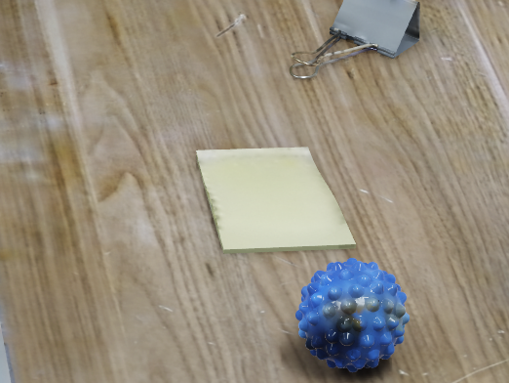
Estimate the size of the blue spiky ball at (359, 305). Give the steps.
Physical size ≈ 6.1 cm
Edges: (317, 357), (387, 272)
Size in the image = √((387 − 317)² + (357 − 272)²) = 110 px
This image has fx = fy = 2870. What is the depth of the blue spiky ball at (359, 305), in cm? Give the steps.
Depth = focal length × physical size ÷ size in the image = 2870 × 6.1 ÷ 110 = 159.2 cm
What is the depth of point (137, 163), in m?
1.78
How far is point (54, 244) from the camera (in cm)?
169.9
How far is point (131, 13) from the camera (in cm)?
195.0
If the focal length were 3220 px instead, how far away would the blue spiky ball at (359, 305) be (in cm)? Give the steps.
Depth = focal length × physical size ÷ size in the image = 3220 × 6.1 ÷ 110 = 178.6 cm
